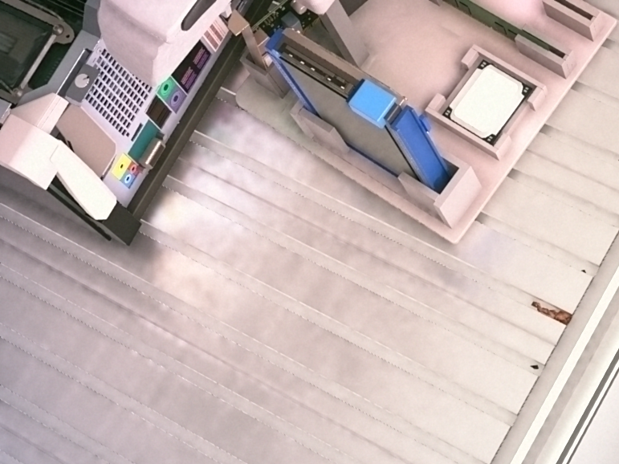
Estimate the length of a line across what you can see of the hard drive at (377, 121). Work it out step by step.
True span ≈ 14.8 cm
Opposite edges: (266, 51), (447, 166)
Span in pixels = √((447 − 266)² + (166 − 51)²) = 214 px
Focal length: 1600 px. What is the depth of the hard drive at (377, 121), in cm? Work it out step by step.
Depth = focal length × true span ÷ span in pixels = 1600 × 14.8 ÷ 214 = 110.7 cm
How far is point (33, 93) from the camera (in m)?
1.085
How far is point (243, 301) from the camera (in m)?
1.176
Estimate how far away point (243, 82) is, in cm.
122.9
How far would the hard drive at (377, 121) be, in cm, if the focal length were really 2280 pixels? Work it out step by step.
Depth = focal length × true span ÷ span in pixels = 2280 × 14.8 ÷ 214 = 157.7 cm
